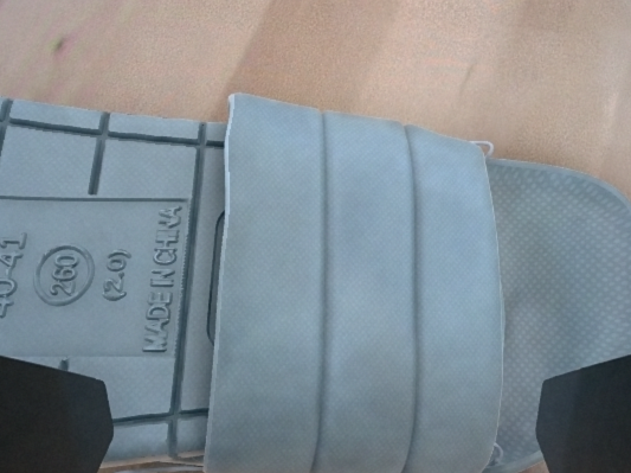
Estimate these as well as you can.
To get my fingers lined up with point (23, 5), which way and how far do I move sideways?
The side offset from the fingertips to point (23, 5) works out to 12.2cm left.
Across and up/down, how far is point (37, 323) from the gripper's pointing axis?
In gripper coordinates, pointing the fingers straight at point (37, 323) calls for a shift of 7.0cm left and 1.2cm down.
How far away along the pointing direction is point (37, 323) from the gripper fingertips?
Measured along the approach axis, the fingertips are short of point (37, 323) by 4.5cm.
